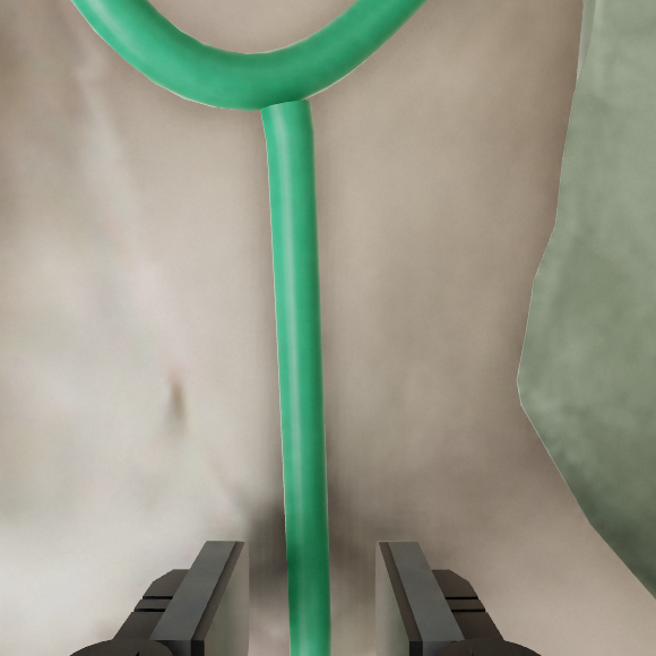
(1) For this image, is point column 339, row 523 less than 300 mm away from the camera?
Solution: yep
(2) Where along the depth axis is the green plastic hanger seen at column 303, row 426, counting from the camera? Tell me briefly.
Solution: It's roughly 97 mm from the lens.
(3) Estimate the camera's range to point column 190, row 484. Tell me briefly.
Solution: Close to 115 mm.
(4) Estimate the distance between the camera and point column 606, row 135. Tell me briefly.
Solution: About 92 mm.
(5) depth from camera for point column 76, row 148
Tell me briefly.
Solution: Depth: 110 mm.
(6) Estimate the camera's range to point column 601, row 572. Tell me briefly.
Solution: Around 128 mm.
(7) In this picture, how far from the camera is point column 114, row 554? Tell me briefly.
Solution: 114 mm.
